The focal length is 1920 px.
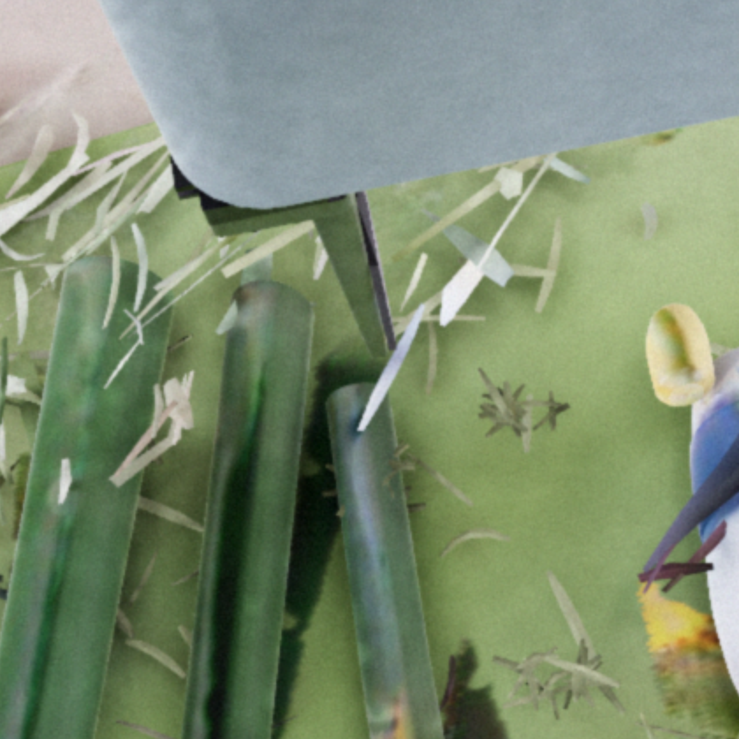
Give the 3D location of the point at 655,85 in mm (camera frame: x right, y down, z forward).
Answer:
(49, -49, 335)

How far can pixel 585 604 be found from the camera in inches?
22.94

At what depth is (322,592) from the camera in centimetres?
59.8

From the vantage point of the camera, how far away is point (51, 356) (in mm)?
628

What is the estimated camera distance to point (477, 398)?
0.630m

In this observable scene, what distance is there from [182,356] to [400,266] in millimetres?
81

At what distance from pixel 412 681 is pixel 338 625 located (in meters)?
0.042

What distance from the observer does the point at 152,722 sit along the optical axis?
581 millimetres

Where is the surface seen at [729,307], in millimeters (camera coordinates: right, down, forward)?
(119, -20, 636)

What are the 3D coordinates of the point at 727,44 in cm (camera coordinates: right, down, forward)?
(6.0, -5.4, 32.6)

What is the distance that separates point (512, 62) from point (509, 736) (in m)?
0.291

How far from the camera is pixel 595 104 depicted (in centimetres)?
33.8

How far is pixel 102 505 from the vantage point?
592mm

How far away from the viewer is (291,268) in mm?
672

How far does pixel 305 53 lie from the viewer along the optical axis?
0.996 ft
